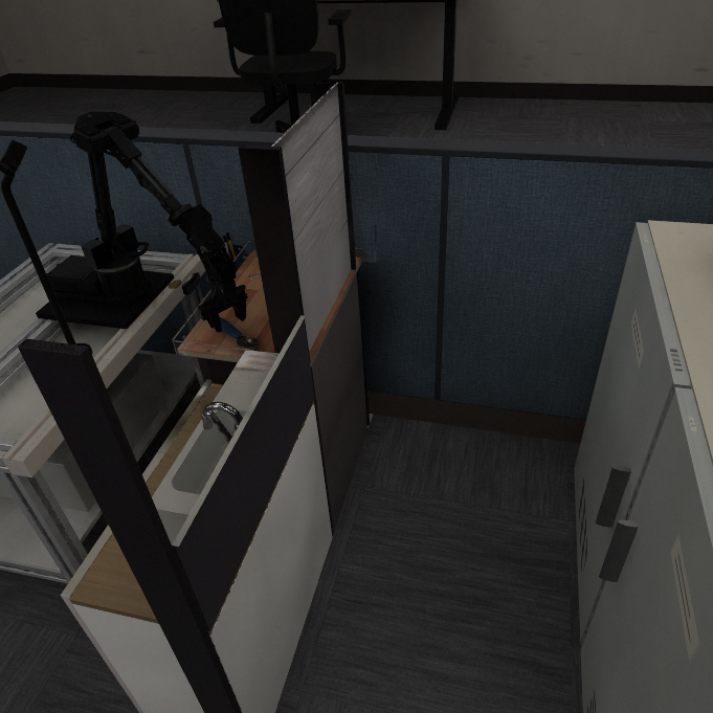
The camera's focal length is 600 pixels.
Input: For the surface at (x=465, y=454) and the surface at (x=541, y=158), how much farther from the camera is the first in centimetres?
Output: 43.3 centimeters.
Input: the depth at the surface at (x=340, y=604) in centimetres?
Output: 130.0 centimeters.
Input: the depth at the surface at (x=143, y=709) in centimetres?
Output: 108.5 centimeters.
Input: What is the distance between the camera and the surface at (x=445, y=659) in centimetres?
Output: 119.9 centimeters.
